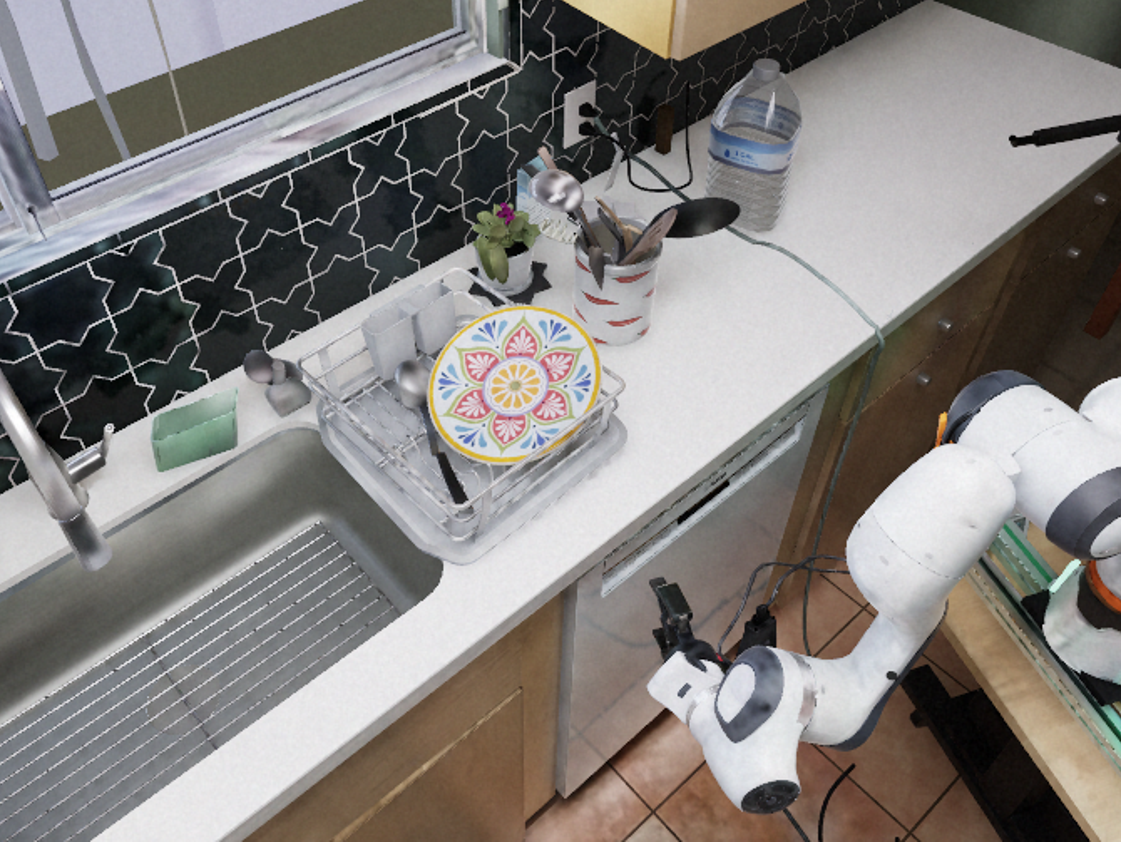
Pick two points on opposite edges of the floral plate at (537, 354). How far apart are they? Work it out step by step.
Real span ~ 26.4 cm
Edges: (438, 433), (583, 326)
Span in pixels = sqrt((583 - 438)**2 + (433 - 326)**2) = 180 px
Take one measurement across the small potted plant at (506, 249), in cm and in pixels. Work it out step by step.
Real span ~ 11.0 cm
Edges: (472, 244), (533, 253)
Span in pixels = sqrt((533 - 472)**2 + (253 - 244)**2) = 62 px
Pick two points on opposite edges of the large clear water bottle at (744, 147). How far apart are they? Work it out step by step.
Real span ~ 15.3 cm
Edges: (709, 140), (794, 157)
Span in pixels = sqrt((794 - 709)**2 + (157 - 140)**2) = 87 px
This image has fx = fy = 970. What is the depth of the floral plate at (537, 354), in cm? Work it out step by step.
Depth = focal length * real span / span in pixels = 970 * 26.4 / 180 = 142.3 cm
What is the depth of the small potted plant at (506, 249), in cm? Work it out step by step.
Depth = focal length * real span / span in pixels = 970 * 11.0 / 62 = 172.1 cm
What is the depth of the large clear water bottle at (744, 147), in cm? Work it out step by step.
Depth = focal length * real span / span in pixels = 970 * 15.3 / 87 = 170.6 cm
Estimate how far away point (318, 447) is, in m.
1.543
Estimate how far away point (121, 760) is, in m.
1.348
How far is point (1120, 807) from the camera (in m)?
1.282
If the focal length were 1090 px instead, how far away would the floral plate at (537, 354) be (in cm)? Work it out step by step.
Depth = focal length * real span / span in pixels = 1090 * 26.4 / 180 = 159.9 cm
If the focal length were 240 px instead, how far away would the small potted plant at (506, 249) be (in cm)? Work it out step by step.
Depth = focal length * real span / span in pixels = 240 * 11.0 / 62 = 42.6 cm
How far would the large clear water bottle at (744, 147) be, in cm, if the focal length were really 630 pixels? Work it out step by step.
Depth = focal length * real span / span in pixels = 630 * 15.3 / 87 = 110.8 cm
